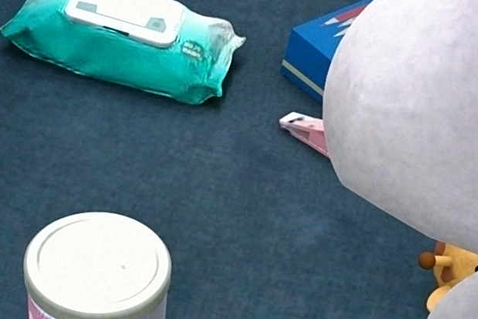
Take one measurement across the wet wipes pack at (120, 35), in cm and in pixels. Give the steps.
True span ≈ 20.1 cm
Opposite edges: (21, 8), (230, 65)
Apparent span = √((230 - 21)² + (65 - 8)²) = 217 px
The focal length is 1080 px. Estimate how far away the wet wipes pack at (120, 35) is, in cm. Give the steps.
Distance = focal length · true span / apparent span = 1080 · 20.1 / 217 = 100.0 cm
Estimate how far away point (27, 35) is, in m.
0.989
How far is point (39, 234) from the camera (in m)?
0.714
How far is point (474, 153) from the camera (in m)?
0.400
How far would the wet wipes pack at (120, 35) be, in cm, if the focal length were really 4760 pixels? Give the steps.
Distance = focal length · true span / apparent span = 4760 · 20.1 / 217 = 440.9 cm
